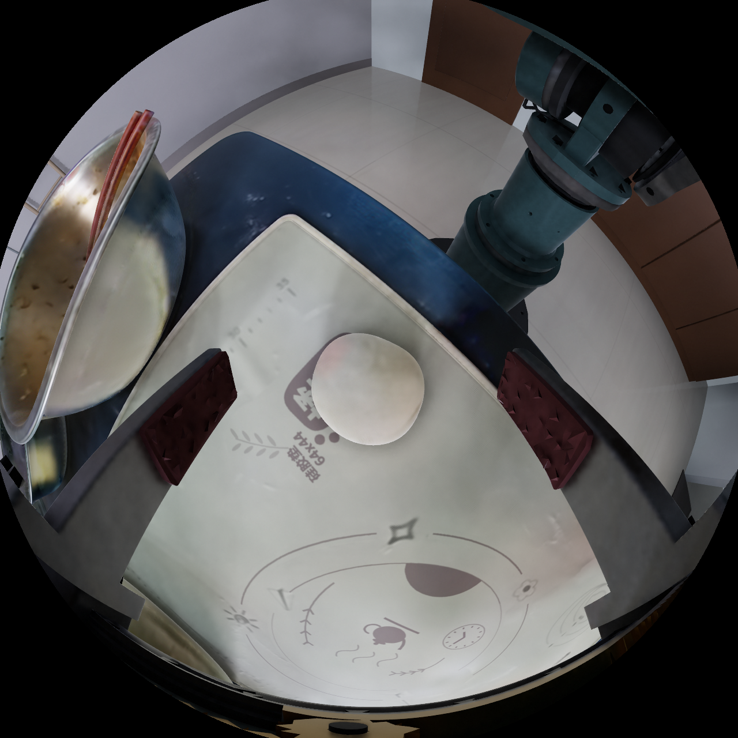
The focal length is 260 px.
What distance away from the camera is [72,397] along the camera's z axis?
3.50 inches

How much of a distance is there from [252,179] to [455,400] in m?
0.267

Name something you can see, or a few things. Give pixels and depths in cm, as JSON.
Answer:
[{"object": "white dough ball", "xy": [367, 384], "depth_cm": 12.9}]

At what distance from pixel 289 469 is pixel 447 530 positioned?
0.115 metres

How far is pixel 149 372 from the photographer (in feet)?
0.546

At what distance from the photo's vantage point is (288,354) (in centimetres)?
16.7

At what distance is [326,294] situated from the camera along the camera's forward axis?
172mm

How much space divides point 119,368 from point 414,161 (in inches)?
60.40

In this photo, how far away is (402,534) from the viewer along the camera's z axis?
0.152 metres

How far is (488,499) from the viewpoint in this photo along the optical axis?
0.505 feet

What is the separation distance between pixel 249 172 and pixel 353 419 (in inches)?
10.16

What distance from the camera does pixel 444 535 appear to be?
0.151 m

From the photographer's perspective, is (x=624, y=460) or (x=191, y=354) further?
(x=191, y=354)

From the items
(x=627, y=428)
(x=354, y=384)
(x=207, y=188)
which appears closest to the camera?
(x=354, y=384)

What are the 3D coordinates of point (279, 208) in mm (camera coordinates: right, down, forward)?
(-75, -136, 186)

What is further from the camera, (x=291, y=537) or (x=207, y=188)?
(x=207, y=188)

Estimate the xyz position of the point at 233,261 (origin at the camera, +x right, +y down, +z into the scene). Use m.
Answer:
(-0.106, -0.084, 0.175)

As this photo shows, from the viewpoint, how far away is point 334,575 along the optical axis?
14.7 cm
